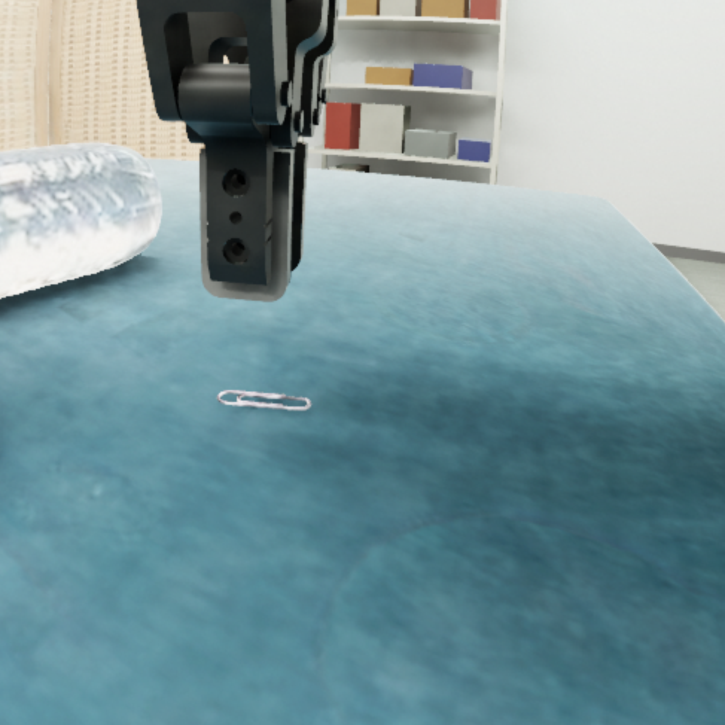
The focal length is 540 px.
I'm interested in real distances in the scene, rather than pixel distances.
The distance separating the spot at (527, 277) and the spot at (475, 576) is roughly 21 cm.
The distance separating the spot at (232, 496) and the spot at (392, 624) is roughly 5 cm.
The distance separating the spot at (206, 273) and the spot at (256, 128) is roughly 5 cm.
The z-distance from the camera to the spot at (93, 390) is 16 cm.
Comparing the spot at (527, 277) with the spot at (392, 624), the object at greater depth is the spot at (527, 277).
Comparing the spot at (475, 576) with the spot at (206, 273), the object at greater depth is the spot at (206, 273).
